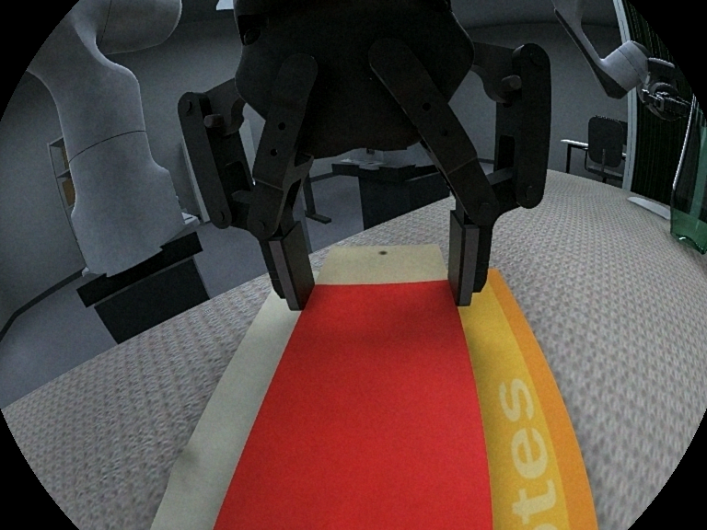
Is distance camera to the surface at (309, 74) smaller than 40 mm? No.
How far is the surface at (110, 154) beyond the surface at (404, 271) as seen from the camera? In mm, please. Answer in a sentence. The surface at (110, 154) sits deeper in the scene than the surface at (404, 271), by 37 mm.
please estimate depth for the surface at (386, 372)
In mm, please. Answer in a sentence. The distance between the camera and the surface at (386, 372) comes out to 83 mm.
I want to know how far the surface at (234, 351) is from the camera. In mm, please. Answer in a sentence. The surface at (234, 351) appears at a camera distance of 130 mm.
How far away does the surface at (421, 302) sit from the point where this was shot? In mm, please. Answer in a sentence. The surface at (421, 302) appears at a camera distance of 111 mm.
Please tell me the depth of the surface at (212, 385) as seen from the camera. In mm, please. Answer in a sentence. The distance between the lens and the surface at (212, 385) is 109 mm.
